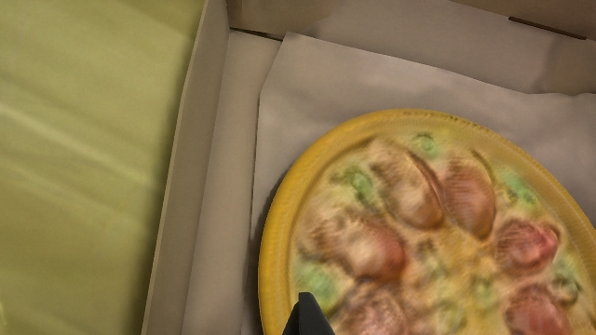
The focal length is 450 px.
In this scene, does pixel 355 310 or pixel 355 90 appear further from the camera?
pixel 355 90

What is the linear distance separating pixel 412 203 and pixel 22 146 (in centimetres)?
16.4

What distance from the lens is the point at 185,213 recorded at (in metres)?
0.17

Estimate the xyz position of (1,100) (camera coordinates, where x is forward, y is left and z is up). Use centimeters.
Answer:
(18.9, 12.4, 2.8)

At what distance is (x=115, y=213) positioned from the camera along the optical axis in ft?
0.59

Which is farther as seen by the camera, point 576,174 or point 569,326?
point 576,174

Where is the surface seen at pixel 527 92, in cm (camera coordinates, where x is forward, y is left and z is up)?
(27.6, -14.0, 4.6)

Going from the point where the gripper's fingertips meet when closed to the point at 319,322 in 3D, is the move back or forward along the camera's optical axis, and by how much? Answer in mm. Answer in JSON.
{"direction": "back", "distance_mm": 23}

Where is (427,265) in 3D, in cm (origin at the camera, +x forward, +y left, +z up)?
(18.9, -5.4, -4.1)

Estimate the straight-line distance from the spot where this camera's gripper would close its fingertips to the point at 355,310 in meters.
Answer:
0.07

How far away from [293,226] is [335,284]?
0.090 ft

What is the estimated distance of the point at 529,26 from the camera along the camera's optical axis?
0.850ft

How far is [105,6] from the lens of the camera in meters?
0.22

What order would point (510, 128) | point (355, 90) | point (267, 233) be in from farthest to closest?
1. point (510, 128)
2. point (355, 90)
3. point (267, 233)

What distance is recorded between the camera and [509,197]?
0.22 meters

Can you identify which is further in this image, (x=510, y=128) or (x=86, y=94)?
(x=510, y=128)

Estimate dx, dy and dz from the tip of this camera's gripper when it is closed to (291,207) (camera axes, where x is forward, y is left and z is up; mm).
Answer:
(65, 4, 21)

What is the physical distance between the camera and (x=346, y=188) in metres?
0.19

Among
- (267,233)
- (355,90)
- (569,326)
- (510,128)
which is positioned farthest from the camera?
(510,128)

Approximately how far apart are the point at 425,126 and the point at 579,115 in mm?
125

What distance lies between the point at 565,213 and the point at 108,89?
0.737 ft

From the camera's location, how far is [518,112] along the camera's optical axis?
0.26 m

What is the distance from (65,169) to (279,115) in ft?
0.31

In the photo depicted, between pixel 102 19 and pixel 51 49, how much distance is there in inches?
1.16

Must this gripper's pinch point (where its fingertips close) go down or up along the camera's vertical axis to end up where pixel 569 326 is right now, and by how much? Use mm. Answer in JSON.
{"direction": "down", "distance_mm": 31}

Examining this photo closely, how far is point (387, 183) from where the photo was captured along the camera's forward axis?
0.653ft

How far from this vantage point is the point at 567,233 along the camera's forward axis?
8.62 inches
